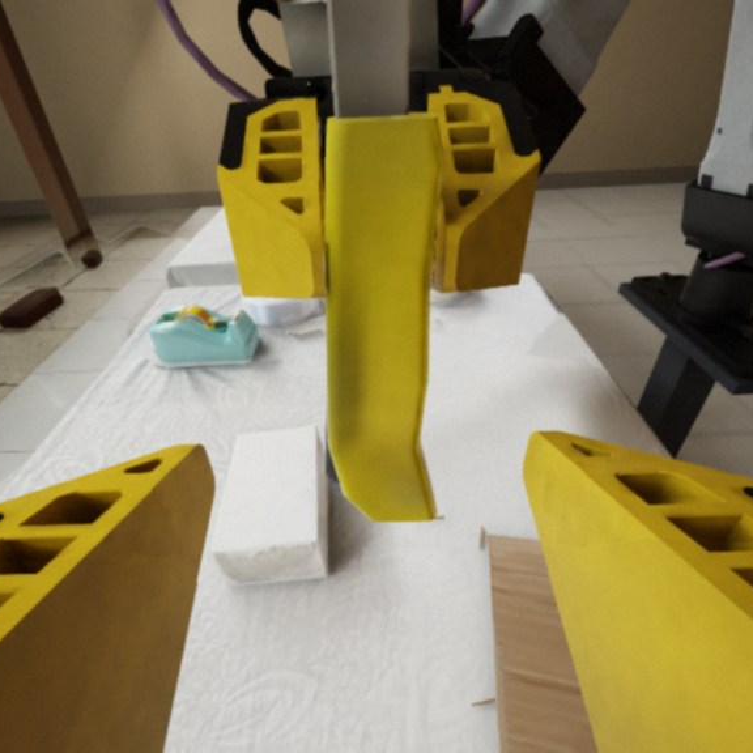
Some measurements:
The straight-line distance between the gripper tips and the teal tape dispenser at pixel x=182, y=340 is 0.410 meters.
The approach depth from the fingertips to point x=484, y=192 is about 0.036 meters.
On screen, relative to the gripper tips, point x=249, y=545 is lower.
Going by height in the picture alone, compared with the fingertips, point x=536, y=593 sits lower.
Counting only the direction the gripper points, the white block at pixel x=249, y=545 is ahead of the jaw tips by 0.078 meters.
